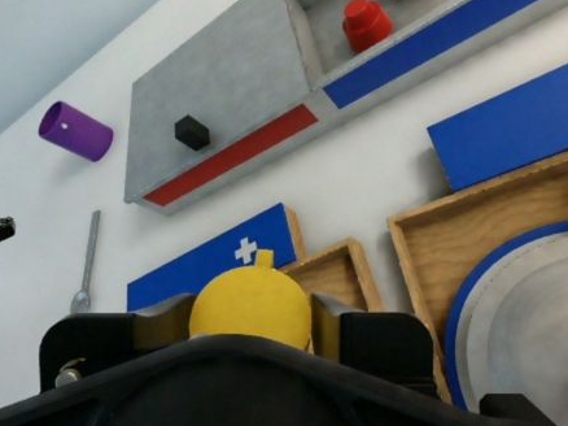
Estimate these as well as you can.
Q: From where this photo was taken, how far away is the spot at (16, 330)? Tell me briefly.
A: Looks like 43.6 centimetres.
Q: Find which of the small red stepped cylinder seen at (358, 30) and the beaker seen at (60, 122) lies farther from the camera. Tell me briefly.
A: The beaker is the more distant one.
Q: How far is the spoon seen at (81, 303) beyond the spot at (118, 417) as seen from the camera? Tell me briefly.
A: 30.9 centimetres behind.
